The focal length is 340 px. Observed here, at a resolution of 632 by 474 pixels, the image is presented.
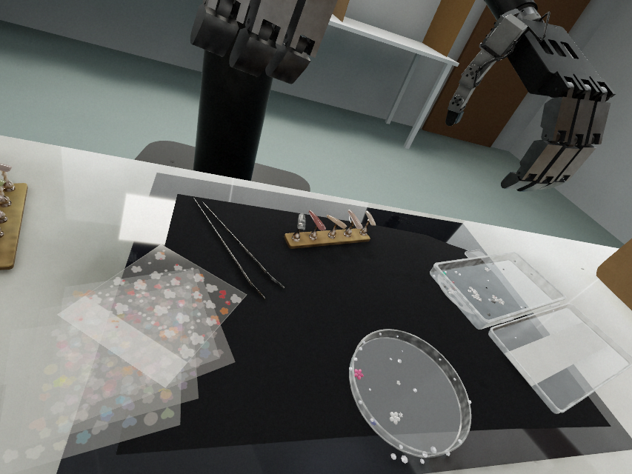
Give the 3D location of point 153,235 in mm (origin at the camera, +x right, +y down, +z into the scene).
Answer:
(-160, -1, 324)

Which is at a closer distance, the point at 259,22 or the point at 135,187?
the point at 259,22

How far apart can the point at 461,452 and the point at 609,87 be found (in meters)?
0.51

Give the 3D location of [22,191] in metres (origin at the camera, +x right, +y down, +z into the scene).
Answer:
(-0.280, -0.043, 0.309)

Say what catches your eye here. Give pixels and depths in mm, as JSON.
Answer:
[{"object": "colorful sticker sheet", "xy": [57, 398], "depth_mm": 198}, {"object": "clear plastic box", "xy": [579, 350], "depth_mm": 380}, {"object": "clear round dish", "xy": [450, 420], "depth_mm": 272}]

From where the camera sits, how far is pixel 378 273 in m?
0.39

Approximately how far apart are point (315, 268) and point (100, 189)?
24.5 centimetres

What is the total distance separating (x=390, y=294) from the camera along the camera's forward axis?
0.37 meters

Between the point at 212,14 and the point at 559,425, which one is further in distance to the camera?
the point at 559,425

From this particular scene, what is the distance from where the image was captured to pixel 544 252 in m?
0.56

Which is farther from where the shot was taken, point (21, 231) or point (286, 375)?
point (21, 231)

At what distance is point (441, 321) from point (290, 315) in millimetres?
166

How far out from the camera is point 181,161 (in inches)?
42.45

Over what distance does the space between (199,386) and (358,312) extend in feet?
0.53

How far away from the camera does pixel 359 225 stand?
1.307ft

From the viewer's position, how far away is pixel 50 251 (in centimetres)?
27.5

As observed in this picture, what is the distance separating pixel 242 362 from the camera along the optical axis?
0.26 metres

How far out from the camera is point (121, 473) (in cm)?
18.3
